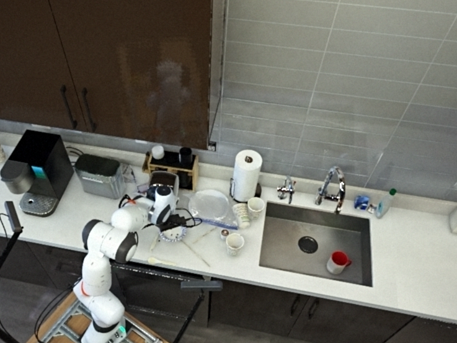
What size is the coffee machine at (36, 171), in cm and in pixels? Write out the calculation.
Real span ≈ 36.0 cm
Opposite edges: (33, 193), (43, 132)
Span in pixels = sqrt((43 - 33)^2 + (193 - 132)^2) = 62 px
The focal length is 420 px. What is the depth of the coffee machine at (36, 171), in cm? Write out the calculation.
Depth = focal length * real span / span in pixels = 420 * 36.0 / 62 = 243.9 cm
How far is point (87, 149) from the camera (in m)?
2.54
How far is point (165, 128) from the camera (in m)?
1.77
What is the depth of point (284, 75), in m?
1.84
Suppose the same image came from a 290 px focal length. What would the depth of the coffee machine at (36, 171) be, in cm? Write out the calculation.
Depth = focal length * real span / span in pixels = 290 * 36.0 / 62 = 168.4 cm
